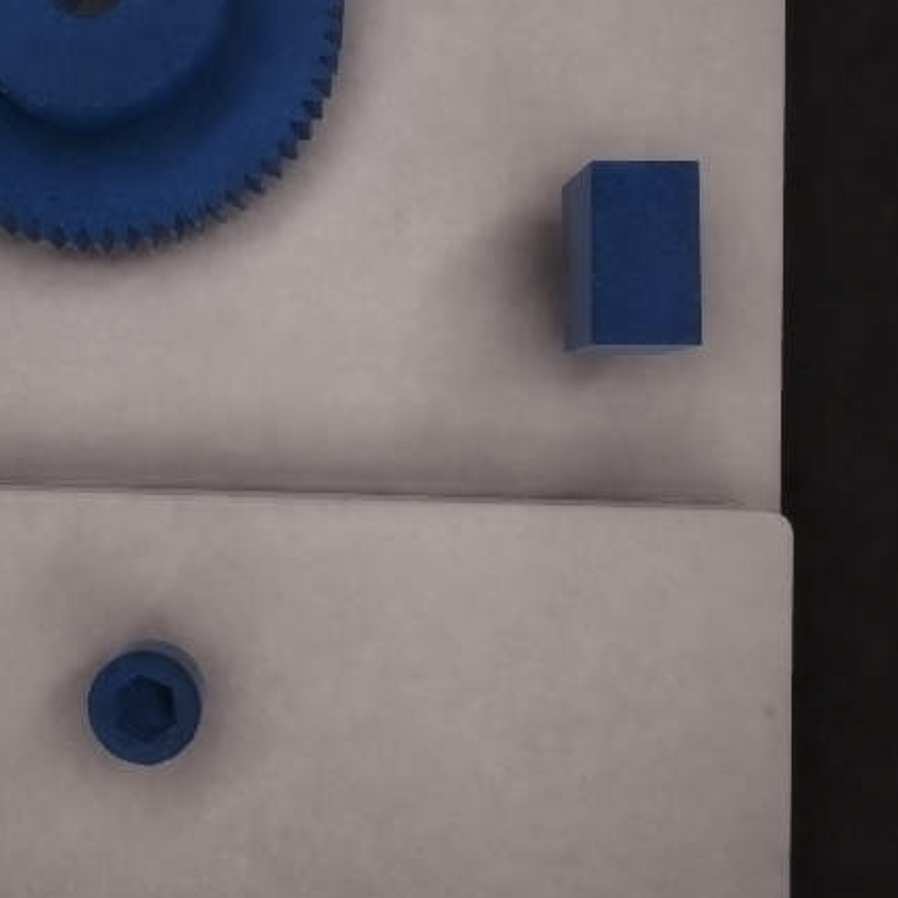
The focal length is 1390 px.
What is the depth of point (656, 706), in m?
0.17
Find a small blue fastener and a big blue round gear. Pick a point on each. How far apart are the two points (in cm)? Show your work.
Small blue fastener: at (132, 688), depth ≈ 15.8 cm
Big blue round gear: at (168, 155), depth ≈ 17.5 cm
Gap in the image plane ≈ 6.3 cm
Depth gap = 17.5 - 15.8 = 1.7 cm
Total distance = sqrt(gap in the image plane^2 + depth gap^2) = sqrt(6.3^2 + 1.7^2) = 6.5 cm
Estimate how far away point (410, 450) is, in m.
0.18
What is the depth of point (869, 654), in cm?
18.4
